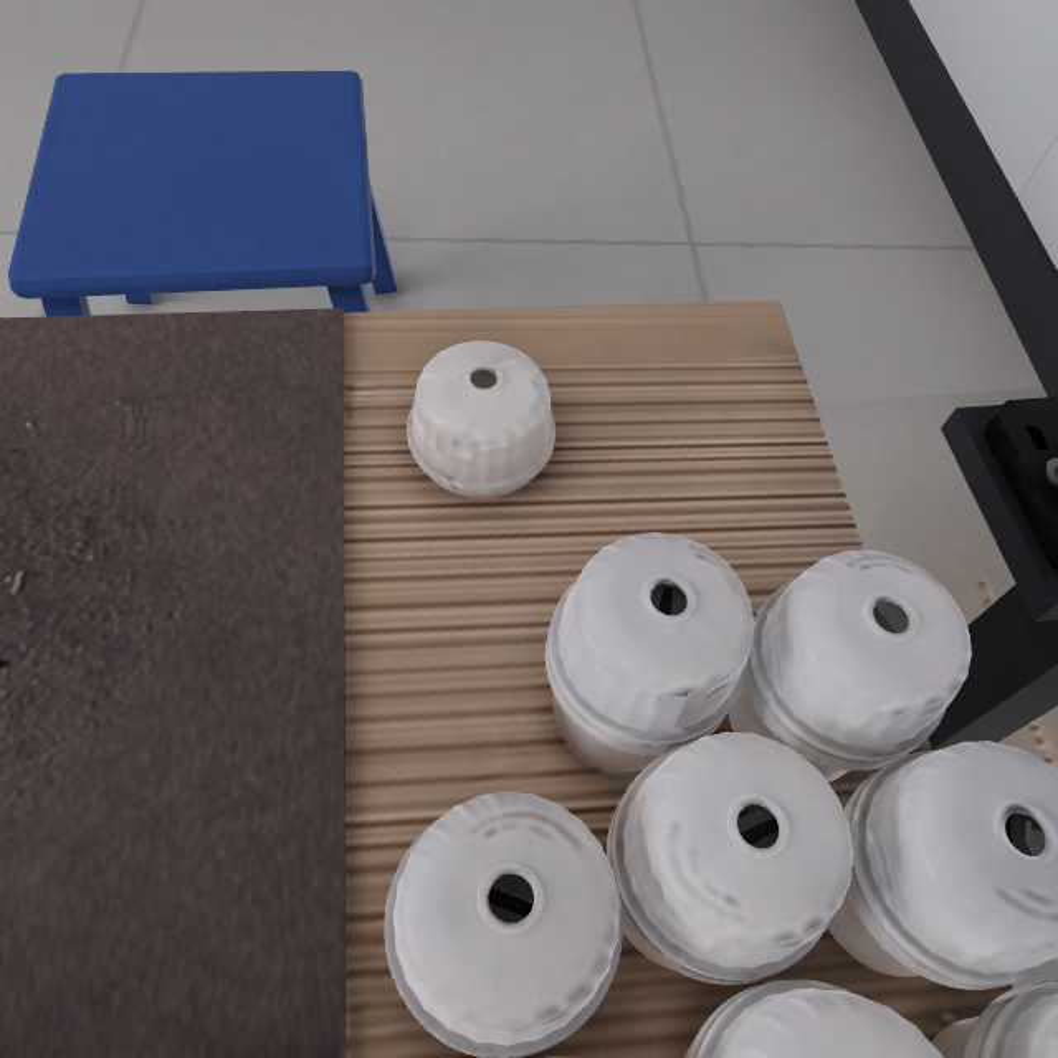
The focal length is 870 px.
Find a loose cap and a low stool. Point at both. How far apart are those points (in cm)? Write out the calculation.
Loose cap: at (505, 404), depth ≈ 26.6 cm
Low stool: at (223, 202), depth ≈ 72.3 cm
Offset across the image ≈ 33.8 cm
Depth offset = 72.3 - 26.6 = 45.7 cm
Distance = √(offset across the image² + depth offset²) = √(33.8² + 45.7²) = 56.8 cm
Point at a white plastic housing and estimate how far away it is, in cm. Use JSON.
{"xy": [655, 951], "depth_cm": 18.3}
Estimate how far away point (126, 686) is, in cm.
24.1
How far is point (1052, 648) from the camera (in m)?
0.394
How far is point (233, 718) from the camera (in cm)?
23.8
